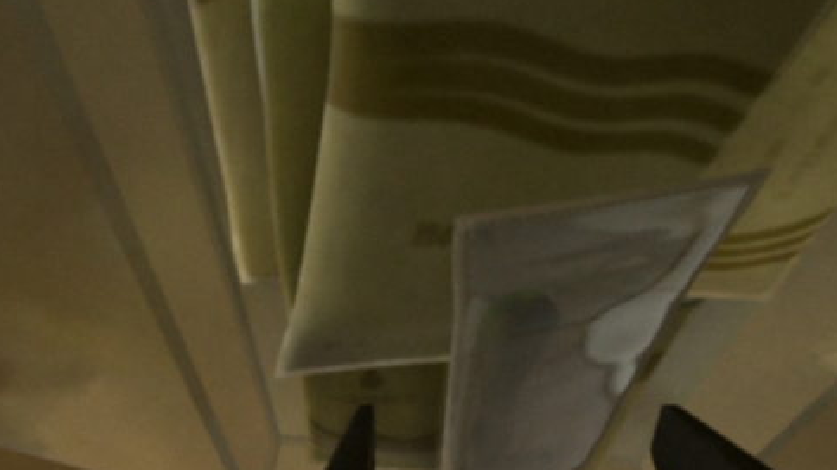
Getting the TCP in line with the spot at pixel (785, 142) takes 5 centimeters right and 6 centimeters up.
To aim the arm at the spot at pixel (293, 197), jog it 4 centimeters left and 5 centimeters up.
